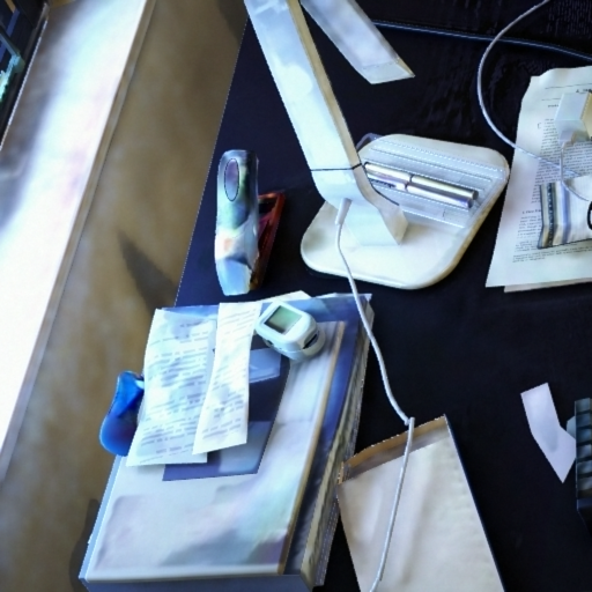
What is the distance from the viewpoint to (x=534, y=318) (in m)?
1.87

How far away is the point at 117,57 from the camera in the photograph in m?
2.28

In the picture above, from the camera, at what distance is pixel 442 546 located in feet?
5.66

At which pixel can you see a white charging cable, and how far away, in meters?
(569,138), 1.969 meters

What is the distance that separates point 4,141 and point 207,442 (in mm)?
568

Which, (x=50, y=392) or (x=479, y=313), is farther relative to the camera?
(x=50, y=392)

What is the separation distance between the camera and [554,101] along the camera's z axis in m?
2.04

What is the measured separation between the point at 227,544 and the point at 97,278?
502mm

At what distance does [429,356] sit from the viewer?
1.89 meters

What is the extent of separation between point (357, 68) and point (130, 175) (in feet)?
1.23

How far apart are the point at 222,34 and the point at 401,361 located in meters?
0.77

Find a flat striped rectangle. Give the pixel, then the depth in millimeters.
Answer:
[565,215], 1921 millimeters

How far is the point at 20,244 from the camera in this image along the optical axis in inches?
84.05

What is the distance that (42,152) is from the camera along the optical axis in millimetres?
2220

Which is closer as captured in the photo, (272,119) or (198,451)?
(198,451)

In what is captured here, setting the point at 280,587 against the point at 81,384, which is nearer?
the point at 280,587

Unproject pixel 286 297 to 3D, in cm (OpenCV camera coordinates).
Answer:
(-0.9, 0.2, 198.2)

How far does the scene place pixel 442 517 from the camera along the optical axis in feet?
5.72

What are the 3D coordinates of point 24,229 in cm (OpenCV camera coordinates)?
(-27.7, -6.8, 214.8)

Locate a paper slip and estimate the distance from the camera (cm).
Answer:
(556,443), 176.3 cm
